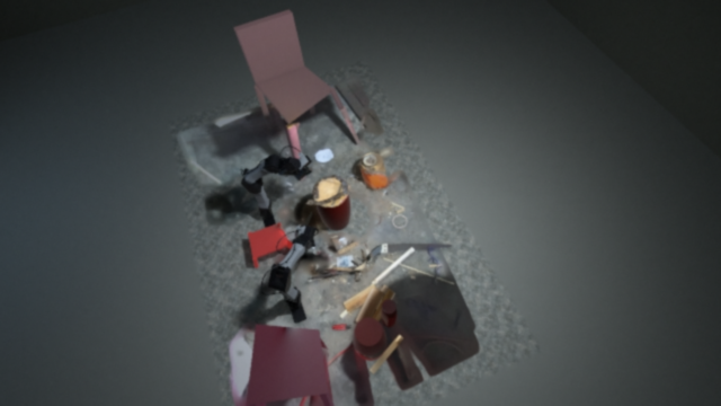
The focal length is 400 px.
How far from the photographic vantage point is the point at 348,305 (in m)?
2.208

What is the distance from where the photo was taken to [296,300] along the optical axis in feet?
6.992

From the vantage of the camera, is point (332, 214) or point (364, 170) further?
point (364, 170)

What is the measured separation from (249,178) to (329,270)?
0.688m

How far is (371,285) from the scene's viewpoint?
225.4cm

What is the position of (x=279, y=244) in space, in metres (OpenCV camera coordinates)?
(-0.470, 0.240, 2.321)

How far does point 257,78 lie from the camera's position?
2493 millimetres

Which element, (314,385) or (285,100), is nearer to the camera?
(314,385)

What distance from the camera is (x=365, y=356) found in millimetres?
1962

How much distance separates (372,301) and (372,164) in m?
0.824

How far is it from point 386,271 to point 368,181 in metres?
0.580

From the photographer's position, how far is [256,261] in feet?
7.540

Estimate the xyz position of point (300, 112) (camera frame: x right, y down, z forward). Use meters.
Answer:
(-0.358, -0.539, 2.363)

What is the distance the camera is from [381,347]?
1.902 metres

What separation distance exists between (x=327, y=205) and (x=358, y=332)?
68.8cm

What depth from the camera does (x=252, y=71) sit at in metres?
2.442
